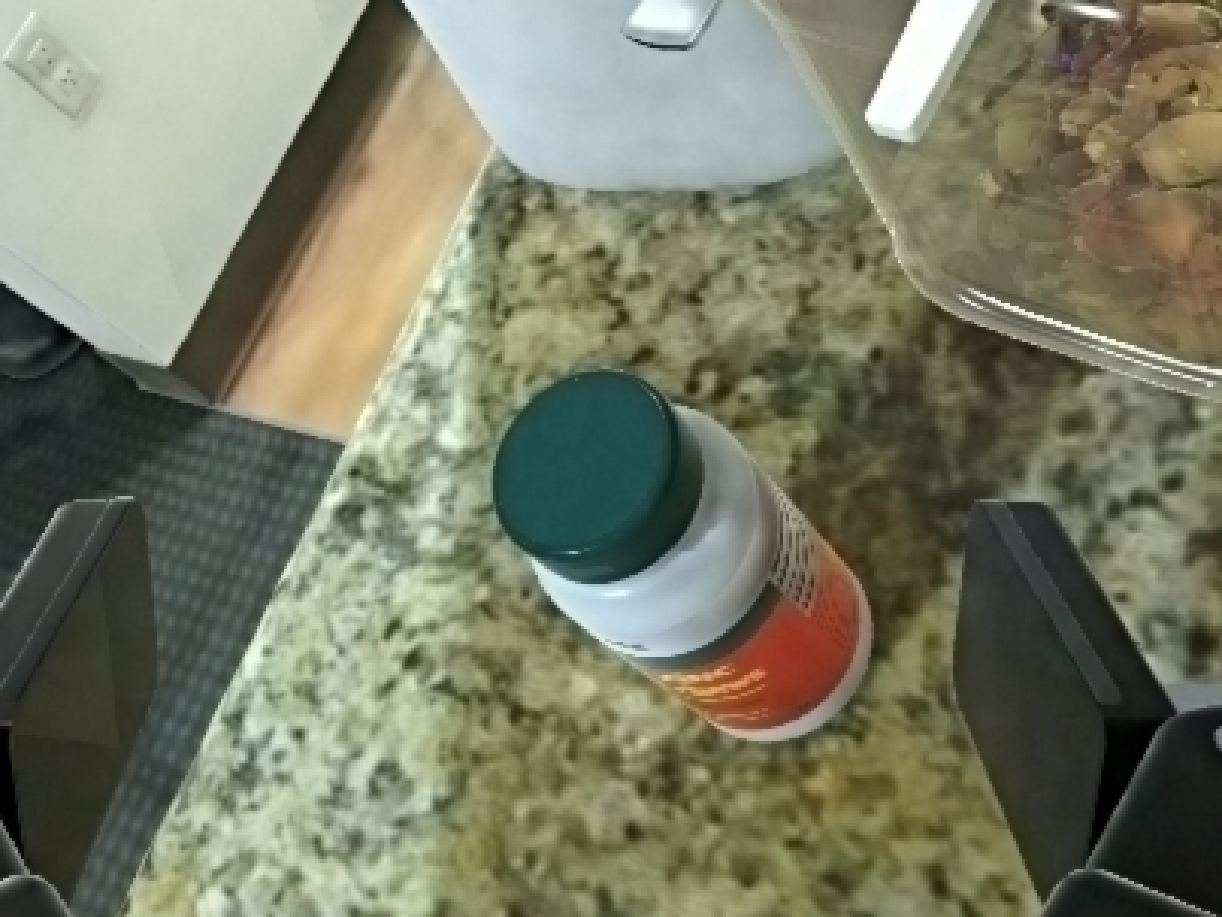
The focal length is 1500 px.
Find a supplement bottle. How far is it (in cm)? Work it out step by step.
Position in the image: (772, 612)
Edge pixels: (648, 677), (801, 511)
Span in the image = √((801 - 648)² + (677 - 511)²) = 226 px
Physical span ≈ 4.8 cm
Depth = focal length · physical span / span in the image = 1500 · 4.8 / 226 = 31.9 cm
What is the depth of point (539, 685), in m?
0.389
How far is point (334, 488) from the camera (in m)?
0.458
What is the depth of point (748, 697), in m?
0.325
